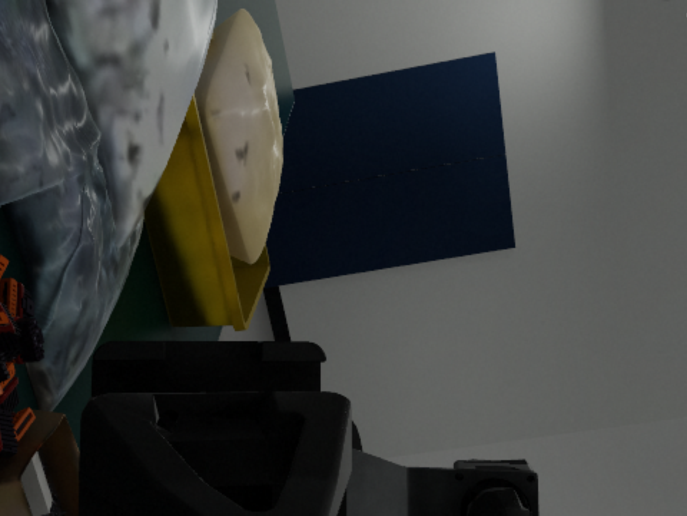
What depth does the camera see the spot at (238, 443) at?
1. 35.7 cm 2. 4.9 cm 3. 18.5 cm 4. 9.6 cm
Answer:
3
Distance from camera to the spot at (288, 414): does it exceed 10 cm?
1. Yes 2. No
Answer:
1
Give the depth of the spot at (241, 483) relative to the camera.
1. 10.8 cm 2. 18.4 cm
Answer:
2
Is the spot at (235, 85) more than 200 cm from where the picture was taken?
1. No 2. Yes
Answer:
1
